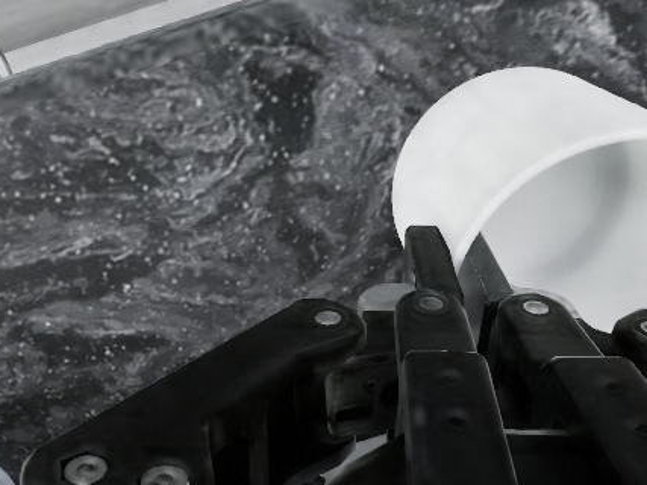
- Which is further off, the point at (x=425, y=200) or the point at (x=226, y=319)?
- the point at (x=226, y=319)
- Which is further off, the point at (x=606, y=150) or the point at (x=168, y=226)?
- the point at (x=168, y=226)
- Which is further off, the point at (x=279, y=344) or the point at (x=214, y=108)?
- the point at (x=214, y=108)
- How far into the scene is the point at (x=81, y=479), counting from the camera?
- 8.5 cm
